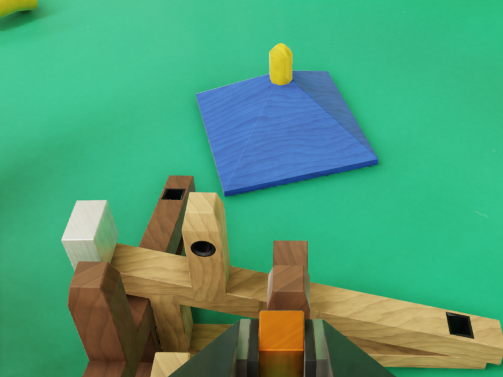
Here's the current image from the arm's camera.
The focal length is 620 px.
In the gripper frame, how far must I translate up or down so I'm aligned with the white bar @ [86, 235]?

Up 19 mm

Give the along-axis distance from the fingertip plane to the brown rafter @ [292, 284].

28 mm

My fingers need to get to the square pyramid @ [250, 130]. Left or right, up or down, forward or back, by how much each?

Left 22 mm; up 38 mm; forward 204 mm

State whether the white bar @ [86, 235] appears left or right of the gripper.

Left

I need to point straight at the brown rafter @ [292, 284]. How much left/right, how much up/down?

Right 3 mm; up 13 mm

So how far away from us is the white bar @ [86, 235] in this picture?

228 mm

